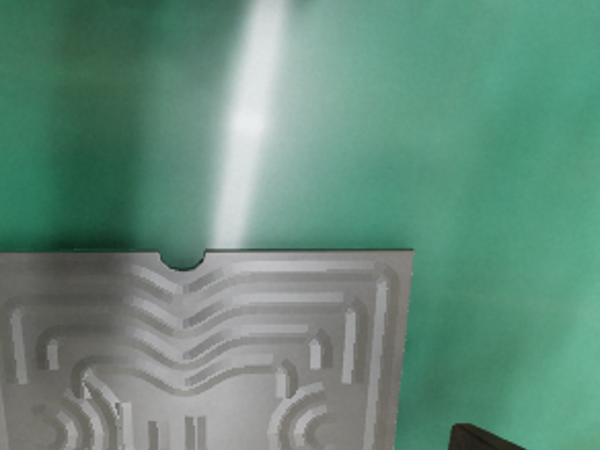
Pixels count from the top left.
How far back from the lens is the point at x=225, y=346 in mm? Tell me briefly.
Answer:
Measured from the camera, the point at x=225, y=346 is 95 mm away.
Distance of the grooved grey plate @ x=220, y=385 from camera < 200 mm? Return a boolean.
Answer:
true
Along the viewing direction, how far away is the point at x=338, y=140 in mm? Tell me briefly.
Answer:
Relative to the camera, the point at x=338, y=140 sits at a depth of 90 mm.
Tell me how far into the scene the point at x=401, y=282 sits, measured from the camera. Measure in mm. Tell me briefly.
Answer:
The z-distance from the camera to the point at x=401, y=282 is 97 mm.
